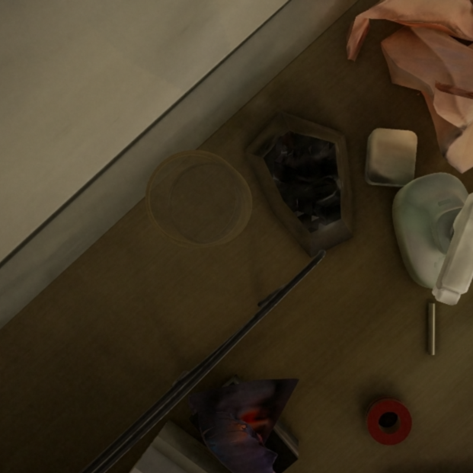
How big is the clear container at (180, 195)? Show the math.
True size ≈ 9.0 cm
Edge pixels: (198, 150), (198, 248)
Apparent size = 248 - 150 = 98 px
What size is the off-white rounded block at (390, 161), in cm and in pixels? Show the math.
True size ≈ 5.8 cm
Edge pixels: (388, 185), (393, 129)
Apparent size = sqrt((393 - 388)^2 + (185 - 129)^2) = 56 px
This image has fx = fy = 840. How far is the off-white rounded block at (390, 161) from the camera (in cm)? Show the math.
Distance = focal length * true size / apparent size = 840 * 5.8 / 56 = 87.0 cm
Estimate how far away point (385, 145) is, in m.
0.87
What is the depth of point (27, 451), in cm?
91.1
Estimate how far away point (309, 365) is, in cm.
91.9
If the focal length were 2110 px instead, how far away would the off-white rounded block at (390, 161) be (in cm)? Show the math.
Distance = focal length * true size / apparent size = 2110 * 5.8 / 56 = 218.5 cm
